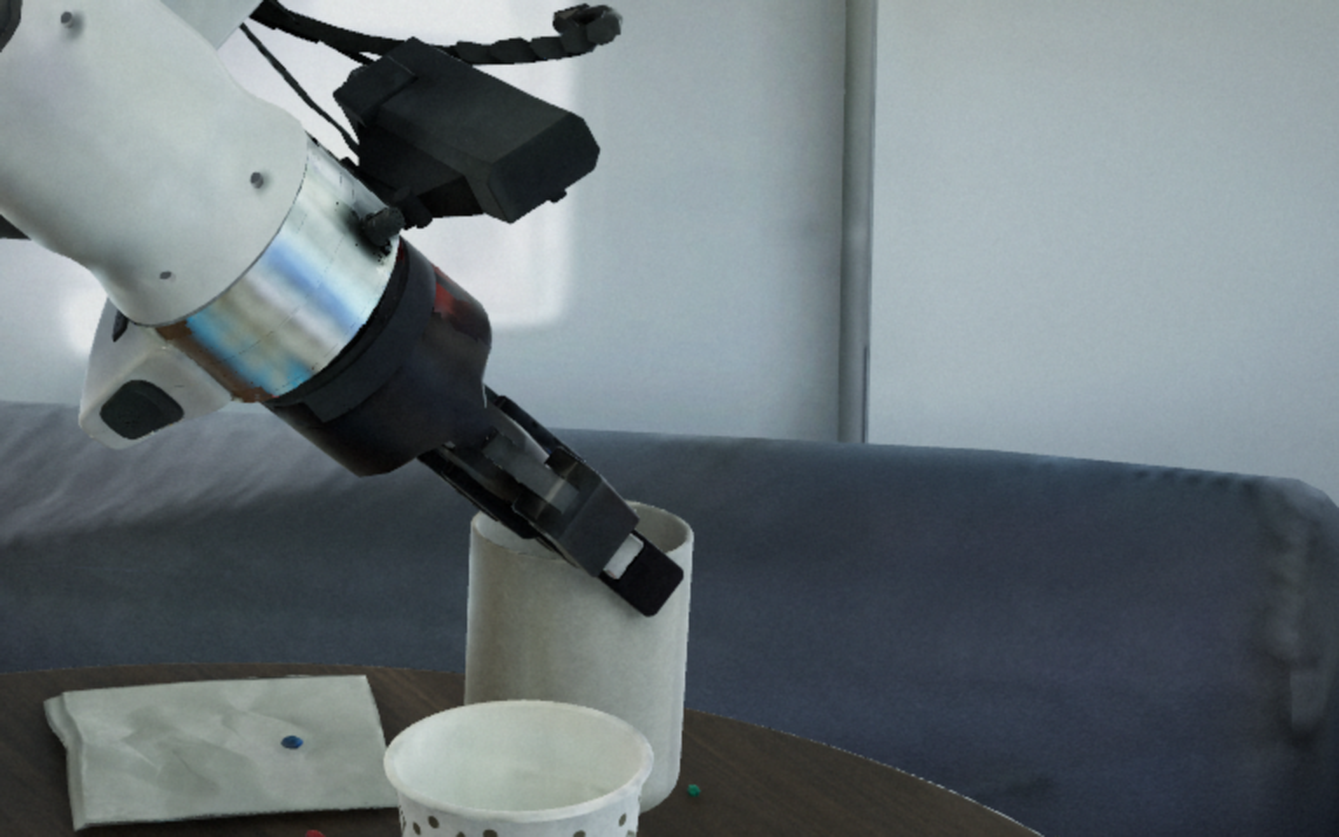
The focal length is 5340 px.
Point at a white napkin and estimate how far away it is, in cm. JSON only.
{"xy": [337, 762], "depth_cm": 203.2}
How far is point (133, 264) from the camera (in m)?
1.74
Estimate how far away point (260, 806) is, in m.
2.00
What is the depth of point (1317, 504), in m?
3.14
